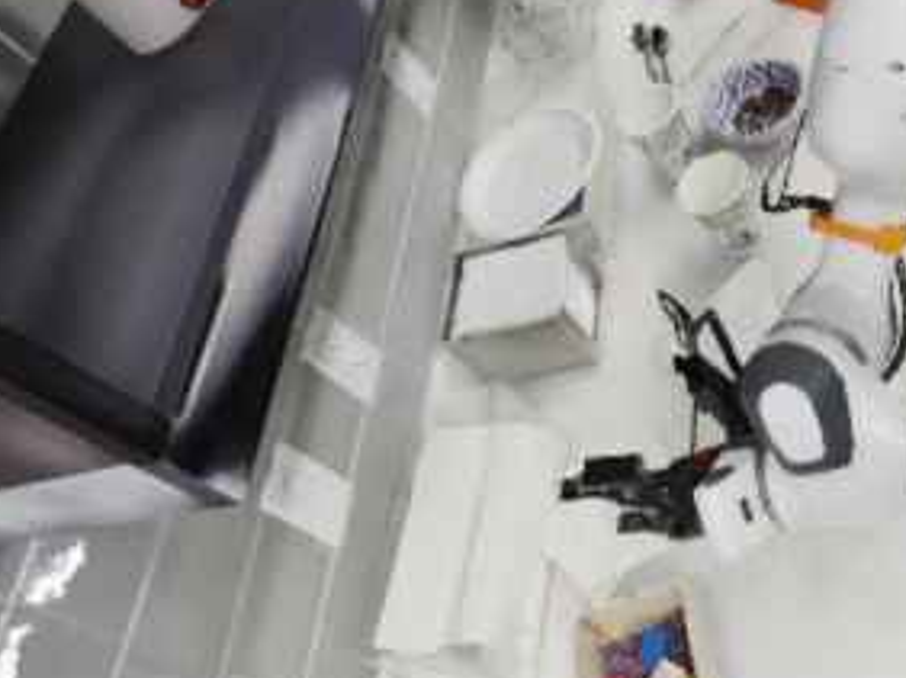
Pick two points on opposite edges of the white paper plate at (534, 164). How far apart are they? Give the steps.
Physical span ≈ 22.4 cm
Edges: (469, 230), (587, 112)
Span in pixels = √((587 − 469)² + (230 − 112)²) = 167 px
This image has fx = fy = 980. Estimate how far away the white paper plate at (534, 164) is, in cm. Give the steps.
Distance = focal length × physical span ÷ span in pixels = 980 × 22.4 ÷ 167 = 131.4 cm
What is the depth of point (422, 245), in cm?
126.5
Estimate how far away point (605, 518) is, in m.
1.11
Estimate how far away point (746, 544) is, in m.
0.80
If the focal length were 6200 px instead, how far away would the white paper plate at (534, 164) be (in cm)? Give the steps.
Distance = focal length × physical span ÷ span in pixels = 6200 × 22.4 ÷ 167 = 831.6 cm
